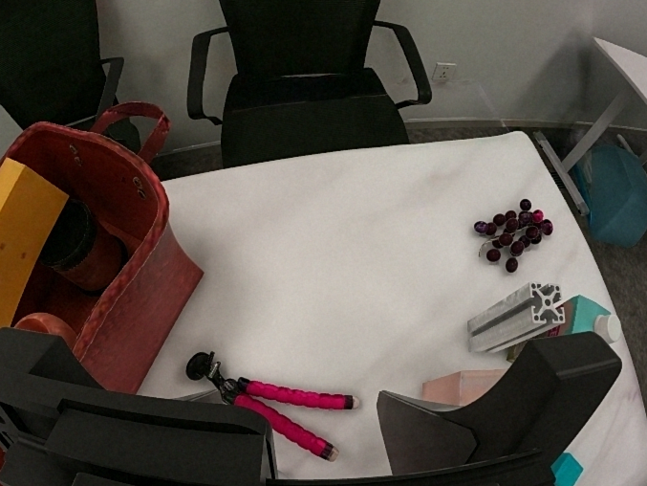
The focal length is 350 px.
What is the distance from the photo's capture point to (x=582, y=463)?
305mm

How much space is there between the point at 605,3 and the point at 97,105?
2005 mm

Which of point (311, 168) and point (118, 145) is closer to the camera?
point (118, 145)

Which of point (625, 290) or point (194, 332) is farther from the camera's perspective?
point (625, 290)

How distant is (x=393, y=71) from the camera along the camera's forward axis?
3.955 feet

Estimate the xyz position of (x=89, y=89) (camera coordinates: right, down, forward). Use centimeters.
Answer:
(-66.8, -45.2, 77.3)

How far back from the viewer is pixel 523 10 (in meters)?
0.966

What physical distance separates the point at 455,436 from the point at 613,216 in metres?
1.731

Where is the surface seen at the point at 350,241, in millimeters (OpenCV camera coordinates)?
(33, -2, 427)

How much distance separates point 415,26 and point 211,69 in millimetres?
718

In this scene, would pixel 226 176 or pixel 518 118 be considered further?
pixel 518 118

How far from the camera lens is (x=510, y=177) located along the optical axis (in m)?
0.497

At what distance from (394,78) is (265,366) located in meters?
1.229

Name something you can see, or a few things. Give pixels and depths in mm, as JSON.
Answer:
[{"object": "pink mini tripod", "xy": [334, 401], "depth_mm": 328}, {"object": "silver aluminium profile", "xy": [525, 315], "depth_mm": 268}, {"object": "dark red grapes", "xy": [535, 239], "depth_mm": 424}]

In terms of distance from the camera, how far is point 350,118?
0.925 metres

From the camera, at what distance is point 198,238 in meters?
0.417

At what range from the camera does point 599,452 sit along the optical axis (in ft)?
1.018

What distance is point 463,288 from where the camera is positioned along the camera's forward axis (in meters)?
0.408
